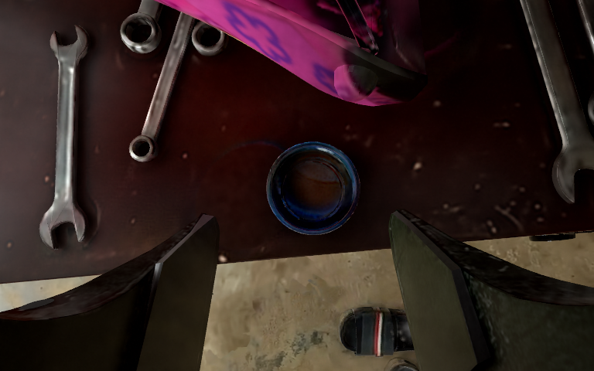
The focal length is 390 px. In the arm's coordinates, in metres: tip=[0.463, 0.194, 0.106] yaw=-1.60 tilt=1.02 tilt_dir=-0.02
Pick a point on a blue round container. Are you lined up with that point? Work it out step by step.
Blue round container: at (315, 200)
Going straight down, the gripper lands at: (301, 214)
Offset right in the image ≈ 0.007 m
Offset up in the image ≈ 0.006 m
Image right, in the arm's axes = (cos(yaw), sin(yaw)) = (cos(-1.60), sin(-1.60)) = (-0.029, -1.000)
Image up, in the arm's axes = (-sin(yaw), cos(yaw)) = (1.000, -0.029)
Move = offset right × image right + offset up × image up = 0.007 × (-0.029, -1.000) + 0.006 × (1.000, -0.029) = (0.006, -0.007) m
Goal = tip + move = (0.463, 0.194) + (0.006, -0.007) = (0.469, 0.187) m
Length of the move = √(0.006² + (-0.007)²) = 0.009 m
Lined up (within 0.02 m)? 0.009 < 0.02, so yes
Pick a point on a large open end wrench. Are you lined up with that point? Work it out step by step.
Large open end wrench: at (562, 104)
Going straight down, the gripper lands at: (301, 214)
Offset right in the image ≈ 0.130 m
Offset up in the image ≈ 0.050 m
Image right, in the arm's axes = (cos(yaw), sin(yaw)) = (cos(-1.60), sin(-1.60)) = (-0.029, -1.000)
Image up, in the arm's axes = (-sin(yaw), cos(yaw)) = (1.000, -0.029)
Move = offset right × image right + offset up × image up = 0.130 × (-0.029, -1.000) + 0.050 × (1.000, -0.029) = (0.046, -0.131) m
Goal = tip + move = (0.463, 0.194) + (0.046, -0.131) = (0.509, 0.063) m
Length of the move = √(0.046² + (-0.131)²) = 0.139 m
Lined up (within 0.02 m)? 0.139 ≥ 0.02, so no
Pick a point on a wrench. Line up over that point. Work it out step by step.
Wrench: at (213, 49)
Going straight down, the gripper lands at: (301, 214)
Offset right in the image ≈ -0.041 m
Offset up in the image ≈ 0.083 m
Image right, in the arm's axes = (cos(yaw), sin(yaw)) = (cos(-1.60), sin(-1.60)) = (-0.029, -1.000)
Image up, in the arm's axes = (-sin(yaw), cos(yaw)) = (1.000, -0.029)
Move = offset right × image right + offset up × image up = -0.041 × (-0.029, -1.000) + 0.083 × (1.000, -0.029) = (0.084, 0.039) m
Goal = tip + move = (0.463, 0.194) + (0.084, 0.039) = (0.547, 0.233) m
Length of the move = √(0.084² + 0.039²) = 0.093 m
Already lined up (within 0.02 m)? 0.093 ≥ 0.02, so no
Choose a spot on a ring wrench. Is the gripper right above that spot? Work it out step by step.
Ring wrench: at (166, 83)
Going straight down, the gripper lands at: (301, 214)
Offset right in the image ≈ -0.066 m
Offset up in the image ≈ 0.067 m
Image right, in the arm's axes = (cos(yaw), sin(yaw)) = (cos(-1.60), sin(-1.60)) = (-0.029, -1.000)
Image up, in the arm's axes = (-sin(yaw), cos(yaw)) = (1.000, -0.029)
Move = offset right × image right + offset up × image up = -0.066 × (-0.029, -1.000) + 0.067 × (1.000, -0.029) = (0.069, 0.064) m
Goal = tip + move = (0.463, 0.194) + (0.069, 0.064) = (0.532, 0.258) m
Length of the move = √(0.069² + 0.064²) = 0.094 m
Lined up (within 0.02 m)? 0.094 ≥ 0.02, so no
